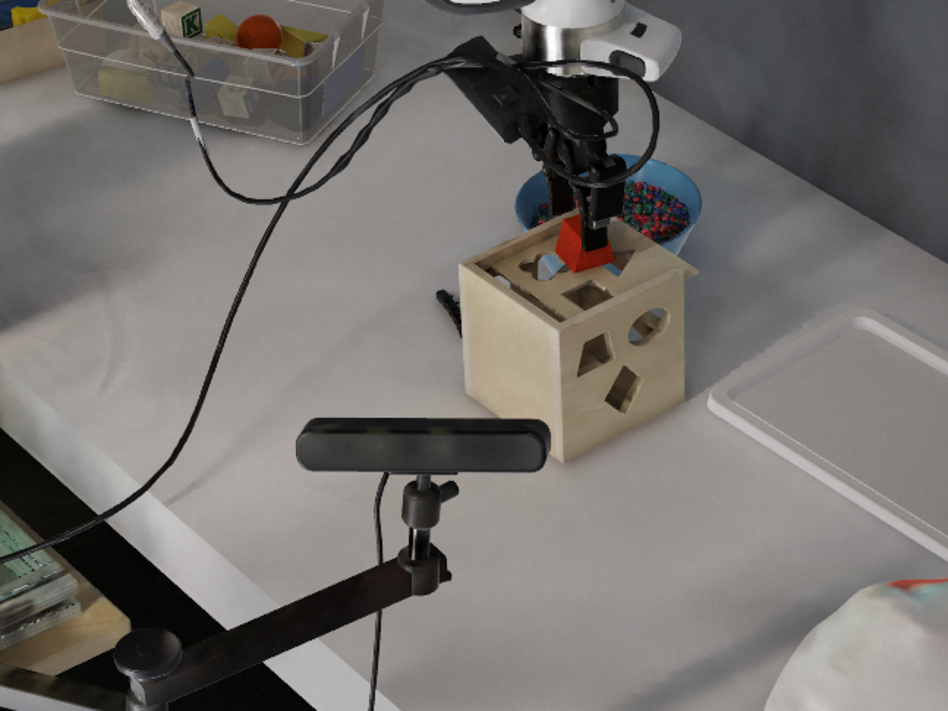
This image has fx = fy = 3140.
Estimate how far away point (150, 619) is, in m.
4.237
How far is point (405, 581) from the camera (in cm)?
220.0
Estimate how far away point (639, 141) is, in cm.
316.5
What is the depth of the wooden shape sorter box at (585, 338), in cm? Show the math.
True size ~ 19.8 cm
Opposite edges: (533, 227), (628, 430)
Size in the image = sqrt((628 - 533)**2 + (430 - 227)**2) = 224 px
Distance from the camera = focal length * true size / size in the image = 3140 * 19.8 / 224 = 277.6 cm
